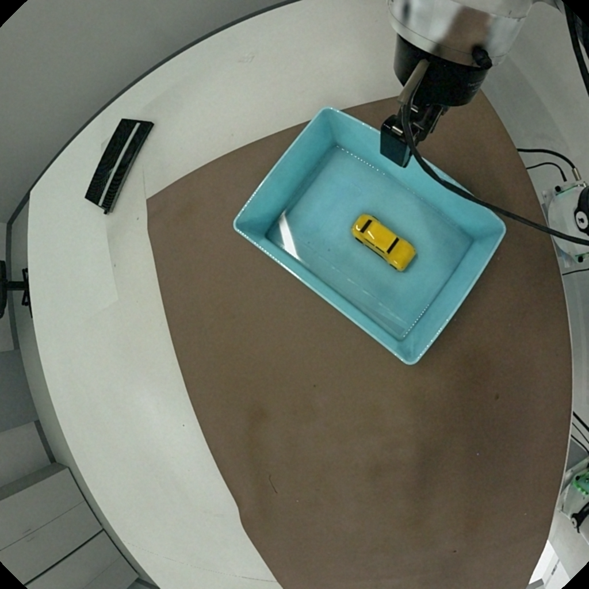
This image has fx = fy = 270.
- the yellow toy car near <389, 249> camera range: 39 cm
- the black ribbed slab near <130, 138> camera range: 55 cm
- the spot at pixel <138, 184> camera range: 56 cm
